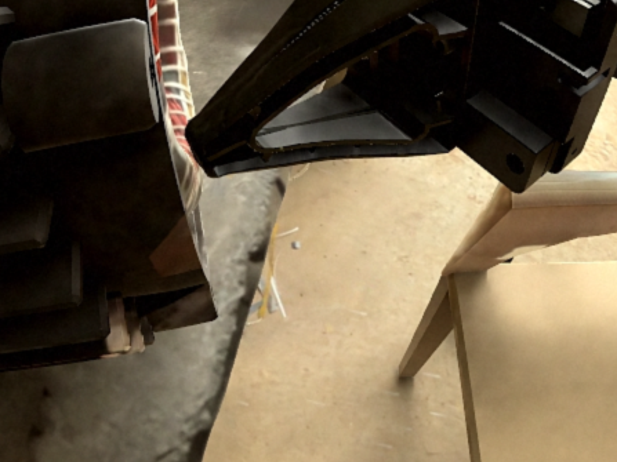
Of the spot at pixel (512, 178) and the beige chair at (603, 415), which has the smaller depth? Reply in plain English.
The spot at pixel (512, 178) is closest.
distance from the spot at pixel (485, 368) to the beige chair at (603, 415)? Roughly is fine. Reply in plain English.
Roughly 16 cm.
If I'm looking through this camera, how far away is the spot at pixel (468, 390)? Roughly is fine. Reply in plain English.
Around 52 cm.
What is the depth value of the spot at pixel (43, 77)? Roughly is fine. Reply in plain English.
7 cm, roughly.
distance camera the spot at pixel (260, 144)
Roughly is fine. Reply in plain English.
Roughly 12 cm from the viewpoint.
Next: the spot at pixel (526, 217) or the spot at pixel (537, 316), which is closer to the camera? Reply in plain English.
It's the spot at pixel (526, 217).
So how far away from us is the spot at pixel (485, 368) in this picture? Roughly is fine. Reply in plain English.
Approximately 53 cm.
